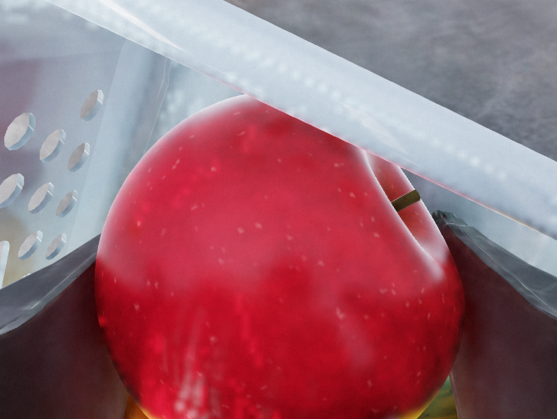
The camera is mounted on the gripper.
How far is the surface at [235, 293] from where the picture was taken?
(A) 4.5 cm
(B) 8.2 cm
B
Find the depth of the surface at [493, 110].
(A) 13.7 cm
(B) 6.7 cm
A
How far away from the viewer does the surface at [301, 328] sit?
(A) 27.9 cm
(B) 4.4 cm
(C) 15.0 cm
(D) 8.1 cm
D
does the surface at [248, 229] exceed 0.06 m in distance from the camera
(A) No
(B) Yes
B
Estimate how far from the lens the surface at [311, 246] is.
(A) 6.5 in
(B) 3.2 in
B
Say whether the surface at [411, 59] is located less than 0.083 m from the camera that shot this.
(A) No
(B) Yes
A
